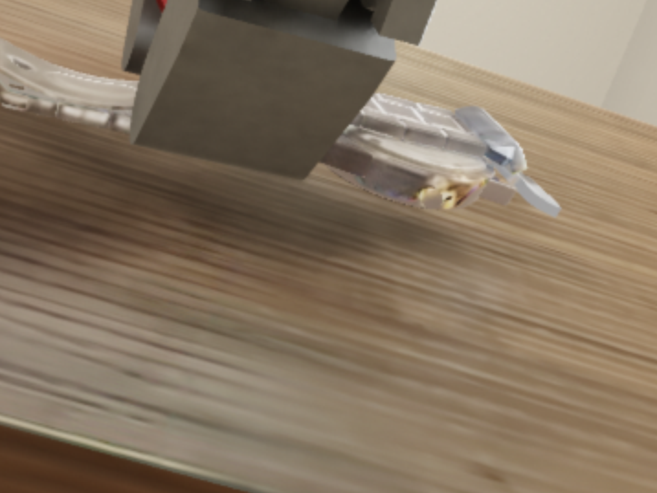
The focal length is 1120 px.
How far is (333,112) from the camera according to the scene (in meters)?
0.20

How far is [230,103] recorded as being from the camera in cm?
19.7

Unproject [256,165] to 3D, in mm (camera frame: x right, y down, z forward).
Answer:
(-14, -16, 217)

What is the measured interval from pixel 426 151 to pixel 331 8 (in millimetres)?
65

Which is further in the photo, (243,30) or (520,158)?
(520,158)

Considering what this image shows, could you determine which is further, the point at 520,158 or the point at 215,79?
the point at 520,158

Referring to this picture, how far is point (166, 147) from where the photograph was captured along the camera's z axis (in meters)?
0.21

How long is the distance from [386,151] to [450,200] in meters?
0.02

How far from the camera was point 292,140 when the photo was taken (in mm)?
208

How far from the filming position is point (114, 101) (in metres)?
0.23

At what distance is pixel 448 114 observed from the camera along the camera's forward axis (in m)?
0.26

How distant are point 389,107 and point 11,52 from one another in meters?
0.08

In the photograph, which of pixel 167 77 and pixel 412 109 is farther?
pixel 412 109

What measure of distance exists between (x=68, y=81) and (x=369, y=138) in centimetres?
6.3

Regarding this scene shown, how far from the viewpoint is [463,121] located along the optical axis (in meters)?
0.26

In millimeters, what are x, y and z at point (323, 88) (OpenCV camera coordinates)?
(-1, -27, 191)

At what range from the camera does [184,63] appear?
186 mm
